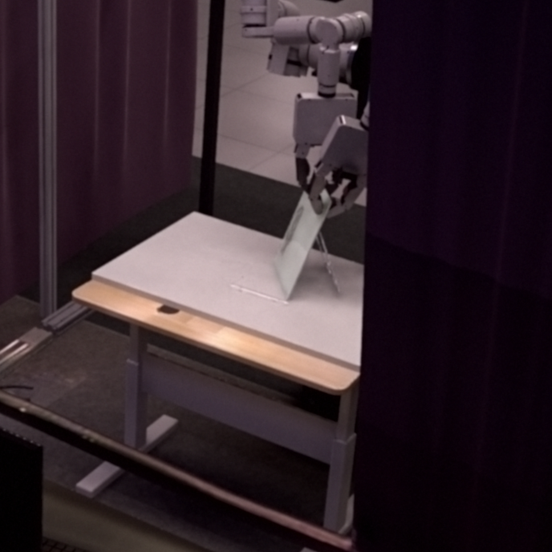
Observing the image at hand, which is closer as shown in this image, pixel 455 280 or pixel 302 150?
pixel 455 280

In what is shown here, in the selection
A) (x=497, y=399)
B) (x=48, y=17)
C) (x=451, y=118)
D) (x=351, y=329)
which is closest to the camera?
(x=451, y=118)

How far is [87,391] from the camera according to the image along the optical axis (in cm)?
418.5

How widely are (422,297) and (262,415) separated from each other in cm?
148.7

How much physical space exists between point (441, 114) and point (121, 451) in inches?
41.74

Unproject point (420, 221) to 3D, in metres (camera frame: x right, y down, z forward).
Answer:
(0.230, -0.088, 2.111)

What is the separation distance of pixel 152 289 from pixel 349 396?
1.934 ft

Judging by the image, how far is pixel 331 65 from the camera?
3.281 m

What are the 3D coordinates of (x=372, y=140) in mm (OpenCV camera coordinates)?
(155, -217, 2122)

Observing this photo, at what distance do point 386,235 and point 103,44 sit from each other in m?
2.916

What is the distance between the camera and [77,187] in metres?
4.911

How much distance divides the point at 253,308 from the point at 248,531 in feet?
2.110

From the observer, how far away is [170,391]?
12.221 ft

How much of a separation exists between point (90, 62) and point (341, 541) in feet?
8.821

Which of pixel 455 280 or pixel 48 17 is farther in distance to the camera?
pixel 48 17

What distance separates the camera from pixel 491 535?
2.254 meters

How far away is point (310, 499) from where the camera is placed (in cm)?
376.9

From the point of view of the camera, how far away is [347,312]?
344.9 centimetres

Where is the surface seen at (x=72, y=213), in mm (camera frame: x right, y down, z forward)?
(-757, -231, 4933)

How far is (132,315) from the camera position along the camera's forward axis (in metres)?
3.389

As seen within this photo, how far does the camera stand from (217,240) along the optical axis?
3775mm

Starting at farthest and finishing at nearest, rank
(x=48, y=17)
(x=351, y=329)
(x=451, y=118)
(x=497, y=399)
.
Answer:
(x=48, y=17)
(x=351, y=329)
(x=497, y=399)
(x=451, y=118)
